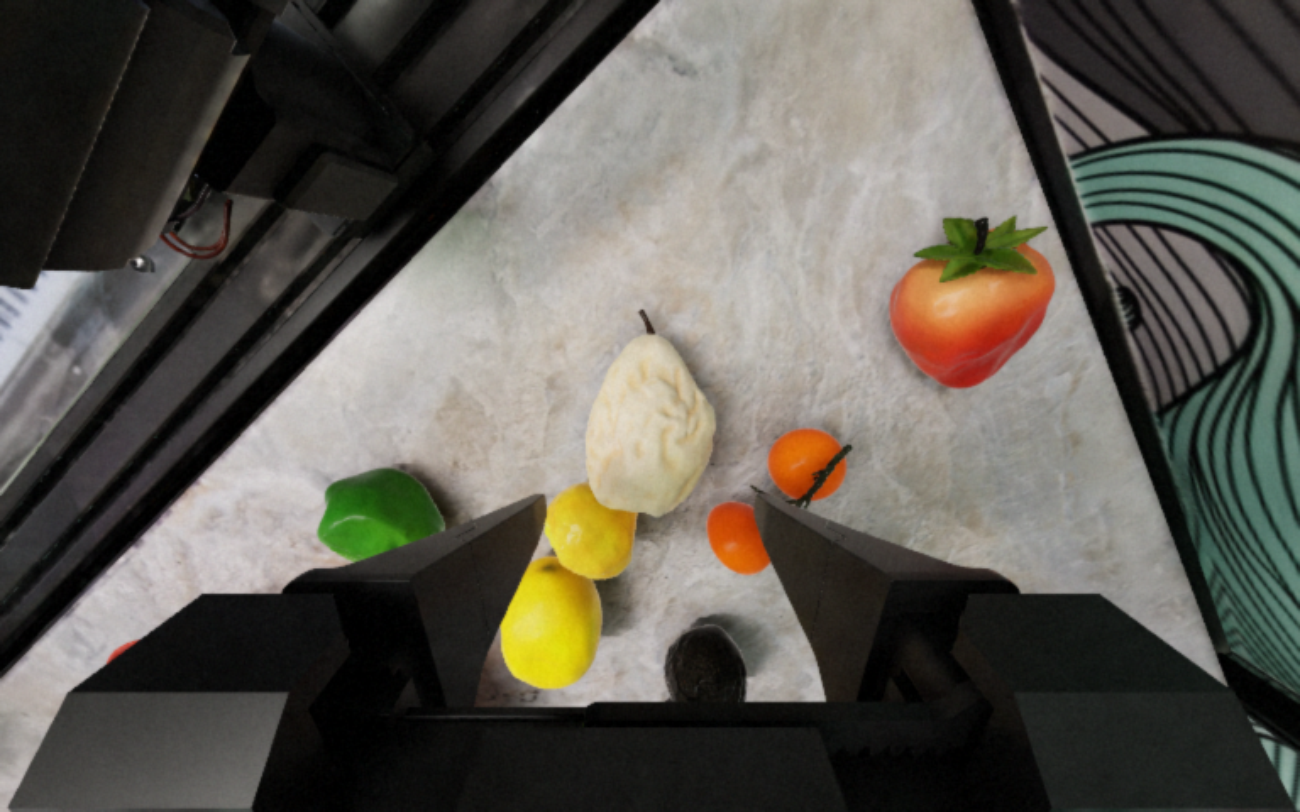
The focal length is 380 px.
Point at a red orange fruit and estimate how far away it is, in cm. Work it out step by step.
Position in the image: (958, 330)
Endpoints: (922, 248), (1030, 337)
Apparent span = √((1030 - 922)² + (337 - 248)²) = 140 px
Actual span ≈ 6.5 cm
Depth = focal length · actual span / apparent span = 380 · 6.5 / 140 = 17.6 cm
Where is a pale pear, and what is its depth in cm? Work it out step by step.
Position in the image: (654, 395)
Endpoints: (618, 509), (682, 360)
Apparent span = √((682 - 618)² + (509 - 360)²) = 162 px
Actual span ≈ 7.8 cm
Depth = focal length · actual span / apparent span = 380 · 7.8 / 162 = 18.3 cm
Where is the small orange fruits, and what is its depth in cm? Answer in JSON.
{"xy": [811, 462], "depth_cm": 20.5}
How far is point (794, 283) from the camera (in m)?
0.202
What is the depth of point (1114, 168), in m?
0.207
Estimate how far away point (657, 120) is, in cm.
17.7
